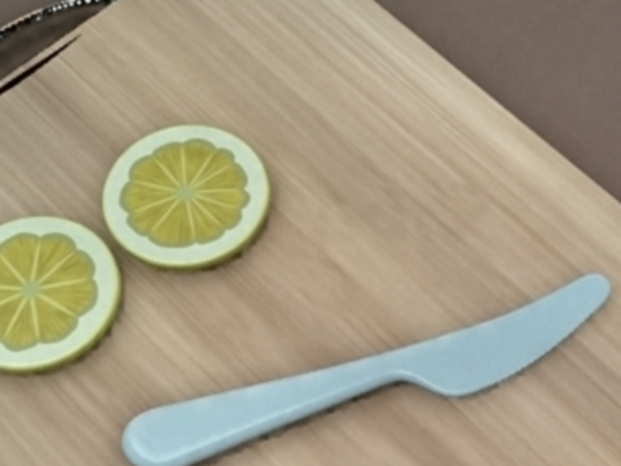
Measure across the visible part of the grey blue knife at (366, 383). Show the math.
True span ≈ 16.2 cm
Endpoints: (127, 458), (589, 315)
Span in pixels = √((589 - 127)² + (458 - 315)²) = 484 px
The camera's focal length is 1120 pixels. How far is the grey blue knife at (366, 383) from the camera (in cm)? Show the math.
Depth = focal length × true span / span in pixels = 1120 × 16.2 / 484 = 37.5 cm
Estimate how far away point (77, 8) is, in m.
0.454
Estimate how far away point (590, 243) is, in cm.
40.7
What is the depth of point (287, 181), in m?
0.413
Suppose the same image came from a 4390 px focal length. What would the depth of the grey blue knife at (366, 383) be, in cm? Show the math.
Depth = focal length × true span / span in pixels = 4390 × 16.2 / 484 = 146.9 cm
